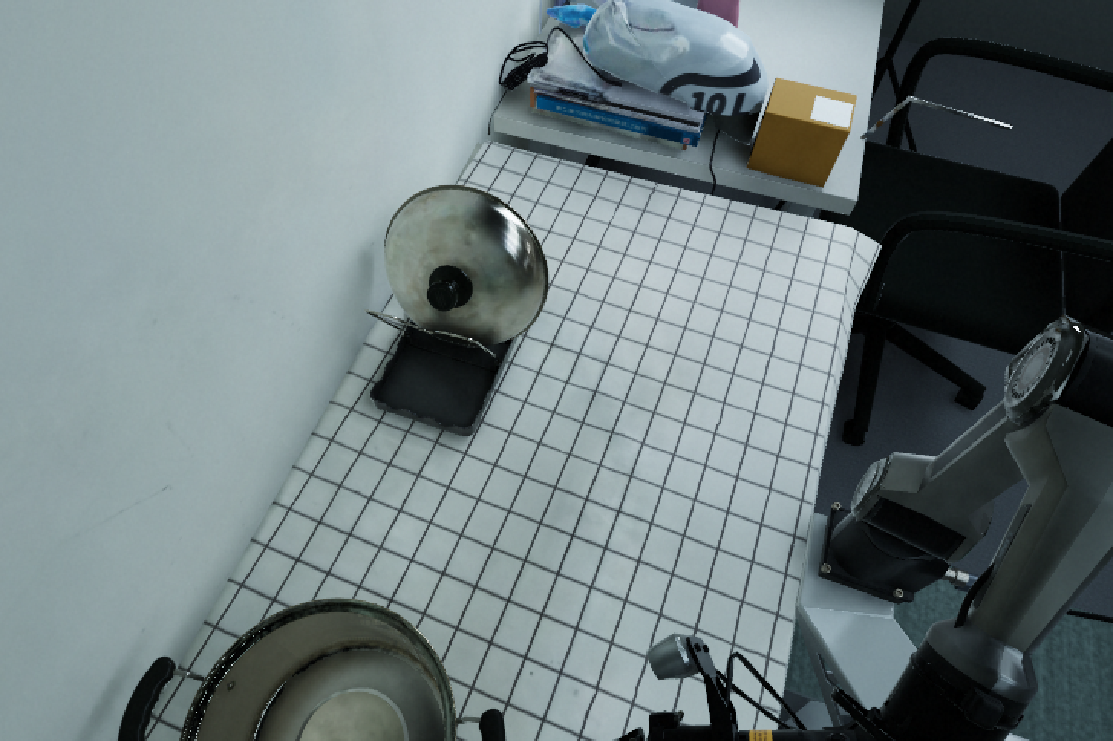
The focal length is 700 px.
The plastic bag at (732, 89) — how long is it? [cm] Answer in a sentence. My estimate is 28.8 centimetres.
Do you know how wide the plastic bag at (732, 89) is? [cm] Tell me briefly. Around 13.6 centimetres across.
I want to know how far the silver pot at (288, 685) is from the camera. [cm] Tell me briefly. Around 70.8 centimetres.
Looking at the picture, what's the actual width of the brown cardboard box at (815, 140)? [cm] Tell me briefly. 12.4 centimetres
